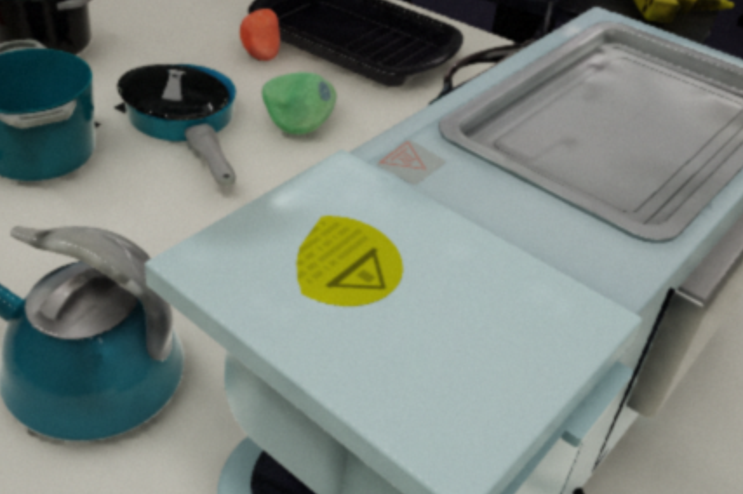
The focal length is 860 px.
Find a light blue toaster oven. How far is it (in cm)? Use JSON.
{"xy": [408, 340], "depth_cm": 36.9}
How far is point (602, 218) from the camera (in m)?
0.449
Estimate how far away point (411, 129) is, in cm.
51.5
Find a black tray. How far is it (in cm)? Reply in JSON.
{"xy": [326, 33], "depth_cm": 104.7}
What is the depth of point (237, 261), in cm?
40.3
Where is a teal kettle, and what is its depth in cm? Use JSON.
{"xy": [105, 392], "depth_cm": 54.4}
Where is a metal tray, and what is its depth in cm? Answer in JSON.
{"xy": [559, 120], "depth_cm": 54.6}
